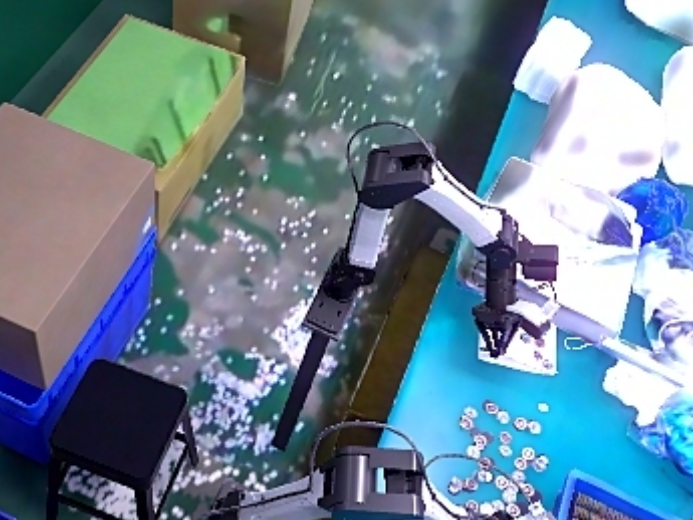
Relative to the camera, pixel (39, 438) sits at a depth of two hundred twenty-three centimetres.
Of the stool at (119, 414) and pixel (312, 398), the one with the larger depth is pixel (312, 398).
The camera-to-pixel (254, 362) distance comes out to two hundred sixty-six centimetres.
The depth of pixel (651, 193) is two hundred seven centimetres.
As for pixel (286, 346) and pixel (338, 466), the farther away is pixel (286, 346).
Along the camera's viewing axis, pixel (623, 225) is one hundred ninety-nine centimetres out.
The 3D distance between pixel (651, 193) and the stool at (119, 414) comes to one hundred twenty-eight centimetres.
